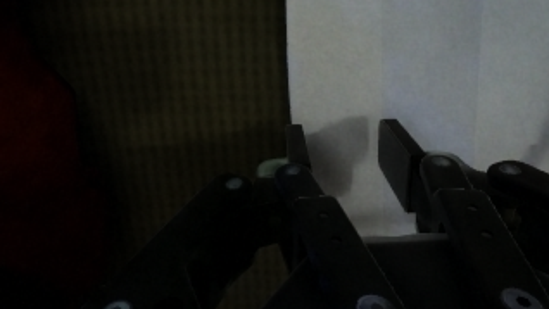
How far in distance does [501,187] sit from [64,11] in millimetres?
173

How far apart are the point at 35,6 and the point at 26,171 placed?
0.223 feet

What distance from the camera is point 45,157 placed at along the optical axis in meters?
0.158

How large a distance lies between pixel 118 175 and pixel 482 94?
0.172 m

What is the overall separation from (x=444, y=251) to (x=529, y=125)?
121 mm

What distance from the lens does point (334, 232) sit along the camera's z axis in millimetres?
91

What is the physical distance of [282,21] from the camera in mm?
161

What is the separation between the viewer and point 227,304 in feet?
0.739

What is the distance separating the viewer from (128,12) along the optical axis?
15.6cm

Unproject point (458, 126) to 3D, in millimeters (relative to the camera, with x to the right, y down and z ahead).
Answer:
(84, -14, 177)

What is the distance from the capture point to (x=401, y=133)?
15.0 centimetres

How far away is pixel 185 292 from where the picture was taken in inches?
3.33

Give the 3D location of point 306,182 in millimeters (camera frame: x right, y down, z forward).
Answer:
(10, 7, 118)

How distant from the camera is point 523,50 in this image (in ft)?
0.533

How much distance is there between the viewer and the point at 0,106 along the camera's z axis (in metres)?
0.150

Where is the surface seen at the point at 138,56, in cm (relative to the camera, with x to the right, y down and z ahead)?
(-5.8, -4.4, 16.5)
